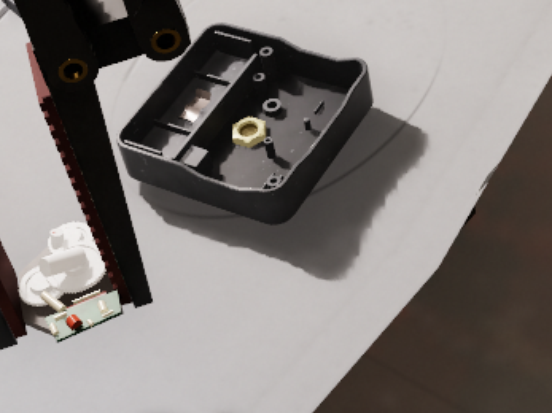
Camera distance of the dark grey plastic housing near [253, 150]? Round it.

~42 cm

Camera distance of pixel [355, 77]? Round it.

~42 cm

Camera distance of pixel [406, 19]? Round it.

~45 cm

Camera distance of pixel [414, 154]? Round it.

~41 cm

Camera distance of pixel [89, 205]? Round it.

~32 cm

Camera distance of pixel [304, 30]? Round it.

~46 cm

